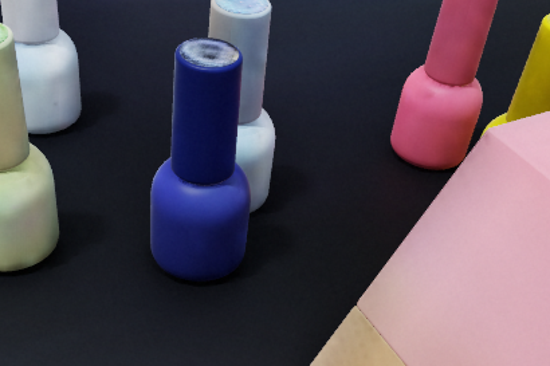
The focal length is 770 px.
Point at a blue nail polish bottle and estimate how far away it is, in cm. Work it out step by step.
Position in the image: (205, 246)
Edges: (150, 218), (248, 223)
Apparent span = √((248 - 150)² + (223 - 218)²) = 98 px
Physical span ≈ 3.1 cm
Depth = focal length × physical span / apparent span = 770 × 3.1 / 98 = 24.4 cm
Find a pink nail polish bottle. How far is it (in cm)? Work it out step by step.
Position in the image: (436, 128)
Edges: (423, 167), (445, 85)
Apparent span = √((445 - 423)² + (167 - 85)²) = 85 px
Physical span ≈ 3.4 cm
Depth = focal length × physical span / apparent span = 770 × 3.4 / 85 = 30.8 cm
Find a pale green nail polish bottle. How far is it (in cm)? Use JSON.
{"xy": [3, 209], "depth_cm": 22.5}
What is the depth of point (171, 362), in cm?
22.4
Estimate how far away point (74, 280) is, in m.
0.244
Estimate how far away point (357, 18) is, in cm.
40.7
